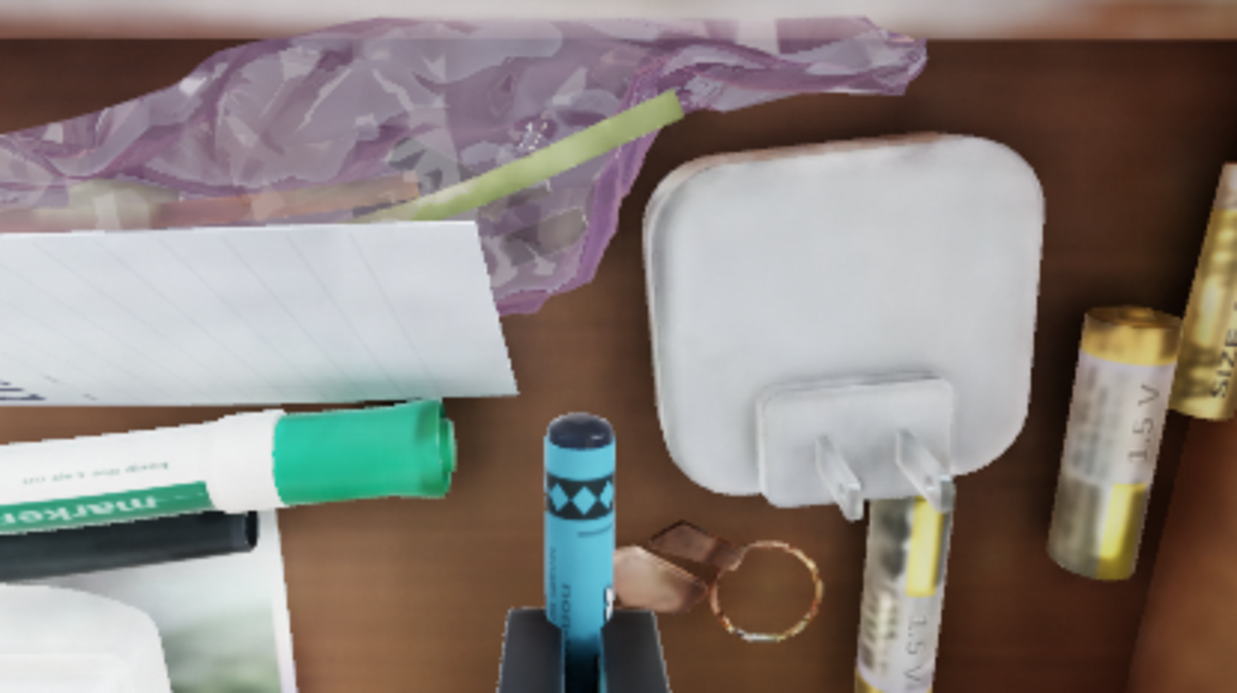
**So how far away from us is the white charger near 900,282 in this picture? Tell me briefly.**
About 12.5 cm from the camera.

**closer to camera: the key ring near 712,554 or the green marker near 150,470? Answer in a sentence.**
The green marker is nearer.

**What width must the gripper clear to close on the white charger near 900,282? Answer in a sentence.**
It's about 6.1 cm across.

**nearer the camera? the battery near 1118,425 or the white to-do list sheet near 437,306
Tell me briefly.**
The white to-do list sheet.

**How long does the battery near 1118,425 measure from end to end? Tell me briefly.**
Approximately 5.1 cm.

